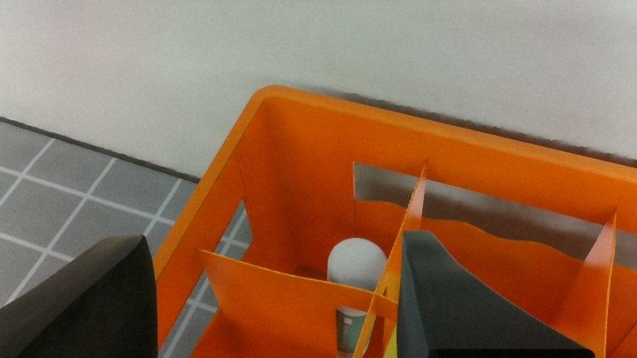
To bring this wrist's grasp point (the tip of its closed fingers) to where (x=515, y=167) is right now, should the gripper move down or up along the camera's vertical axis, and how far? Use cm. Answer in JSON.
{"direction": "up", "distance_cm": 2.0}

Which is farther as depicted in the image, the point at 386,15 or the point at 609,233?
the point at 386,15

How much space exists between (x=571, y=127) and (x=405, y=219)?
0.084 metres

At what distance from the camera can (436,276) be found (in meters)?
0.073

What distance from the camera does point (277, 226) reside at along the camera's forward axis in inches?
10.98

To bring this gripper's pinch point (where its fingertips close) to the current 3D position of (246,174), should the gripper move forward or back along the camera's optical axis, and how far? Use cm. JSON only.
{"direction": "forward", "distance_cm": 12.9}

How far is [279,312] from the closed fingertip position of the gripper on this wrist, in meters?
0.122

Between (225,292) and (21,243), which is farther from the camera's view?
(21,243)

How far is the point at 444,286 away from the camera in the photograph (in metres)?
0.070

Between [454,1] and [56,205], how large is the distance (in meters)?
0.264

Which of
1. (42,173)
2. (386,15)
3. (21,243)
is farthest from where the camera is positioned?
(42,173)

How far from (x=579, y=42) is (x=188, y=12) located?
0.161 meters

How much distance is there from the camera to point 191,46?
292mm

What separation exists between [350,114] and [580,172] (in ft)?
0.260

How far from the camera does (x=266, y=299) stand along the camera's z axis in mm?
216

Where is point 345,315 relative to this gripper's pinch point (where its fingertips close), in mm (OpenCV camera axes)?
(16, 30, 108)

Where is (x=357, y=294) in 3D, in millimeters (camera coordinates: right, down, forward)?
(12, 35, 186)

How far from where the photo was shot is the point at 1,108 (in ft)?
1.383

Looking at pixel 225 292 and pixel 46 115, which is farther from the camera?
pixel 46 115

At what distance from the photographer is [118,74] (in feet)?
1.097

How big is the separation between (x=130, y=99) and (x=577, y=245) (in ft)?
0.808

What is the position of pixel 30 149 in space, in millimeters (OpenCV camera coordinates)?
(-183, -19, 396)

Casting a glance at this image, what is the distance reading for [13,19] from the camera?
1.089ft

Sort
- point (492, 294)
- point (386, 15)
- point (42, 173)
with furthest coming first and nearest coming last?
point (42, 173) → point (386, 15) → point (492, 294)

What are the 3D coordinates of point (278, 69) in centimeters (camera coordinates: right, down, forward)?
(-1.8, -4.9, 28.0)

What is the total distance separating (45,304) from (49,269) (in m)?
0.297

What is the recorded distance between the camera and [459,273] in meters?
0.075
